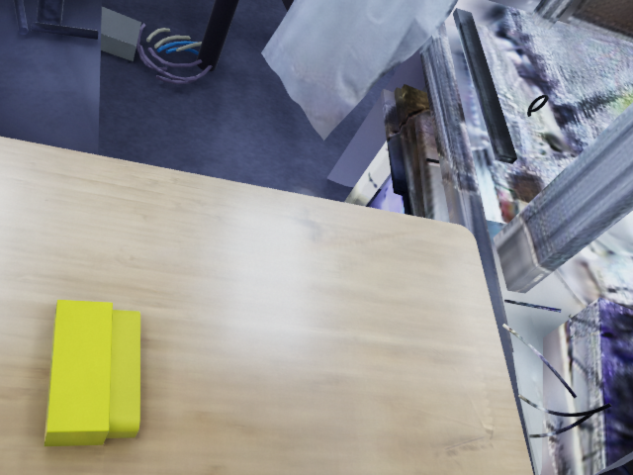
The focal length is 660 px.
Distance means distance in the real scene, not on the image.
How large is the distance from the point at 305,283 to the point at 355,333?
0.064 metres

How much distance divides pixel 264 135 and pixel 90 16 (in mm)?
1019

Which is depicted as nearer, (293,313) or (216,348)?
(216,348)

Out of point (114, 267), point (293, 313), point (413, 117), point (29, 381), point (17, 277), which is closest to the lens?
point (29, 381)

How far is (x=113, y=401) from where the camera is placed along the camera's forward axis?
1.467 feet

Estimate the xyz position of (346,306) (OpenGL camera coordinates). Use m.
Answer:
(0.028, -0.063, -0.603)

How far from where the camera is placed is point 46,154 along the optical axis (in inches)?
22.50

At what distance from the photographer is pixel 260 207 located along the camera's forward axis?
62.9cm

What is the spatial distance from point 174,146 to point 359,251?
1.116m

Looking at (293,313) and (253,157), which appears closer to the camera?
(293,313)

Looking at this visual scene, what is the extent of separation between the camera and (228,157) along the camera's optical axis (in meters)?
1.708

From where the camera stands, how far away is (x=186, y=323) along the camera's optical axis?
1.749 ft

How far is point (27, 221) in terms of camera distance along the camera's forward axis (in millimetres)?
530

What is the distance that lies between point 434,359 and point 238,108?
134.2cm

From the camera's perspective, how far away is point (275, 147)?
179.1 cm

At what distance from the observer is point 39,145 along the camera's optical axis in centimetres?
57.3

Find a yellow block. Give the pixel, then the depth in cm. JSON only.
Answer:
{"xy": [95, 355], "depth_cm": 45.8}

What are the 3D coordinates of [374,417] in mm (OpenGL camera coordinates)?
(48, -150, -550)
